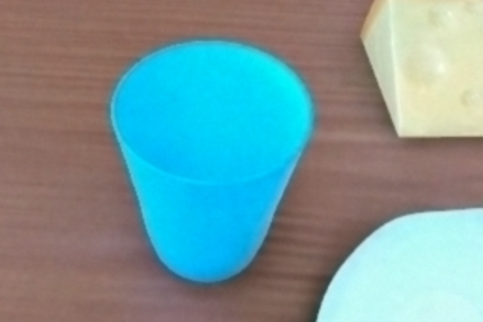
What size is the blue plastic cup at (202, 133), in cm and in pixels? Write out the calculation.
Physical span ≈ 5.4 cm
Endpoints: (154, 245), (242, 45)
Apparent span = √((242 − 154)² + (245 − 45)²) = 219 px
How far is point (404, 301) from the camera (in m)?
0.110
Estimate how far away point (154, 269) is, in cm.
14.7
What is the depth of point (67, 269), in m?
0.147
